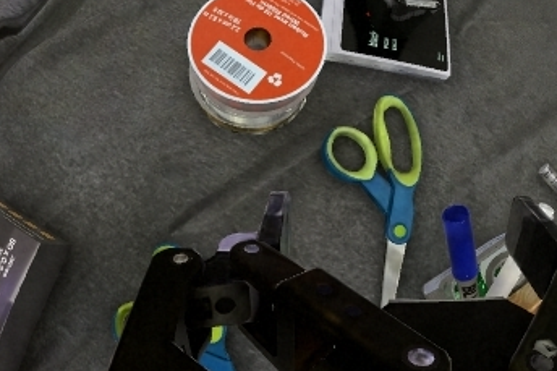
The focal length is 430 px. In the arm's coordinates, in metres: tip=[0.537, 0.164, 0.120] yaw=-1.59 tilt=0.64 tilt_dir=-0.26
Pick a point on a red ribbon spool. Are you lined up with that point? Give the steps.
Red ribbon spool: pixel (222, 29)
Spot straight below the gripper: (322, 243)
Error right in the picture ≈ -0.089 m
Error up in the picture ≈ 0.138 m
Picture right, in the arm's axes = (cos(yaw), sin(yaw)) = (cos(-1.59), sin(-1.59)) = (-0.019, -1.000)
Picture up, in the arm's axes = (-sin(yaw), cos(yaw)) = (1.000, -0.019)
Move = error right × picture right + error up × picture up = -0.089 × (-0.019, -1.000) + 0.138 × (1.000, -0.019) = (0.140, 0.086) m
Goal = tip + move = (0.537, 0.164) + (0.140, 0.086) = (0.677, 0.250) m
Distance to move = √(0.140² + 0.086²) = 0.164 m
Lined up (within 0.02 m)? 0.164 ≥ 0.02, so no
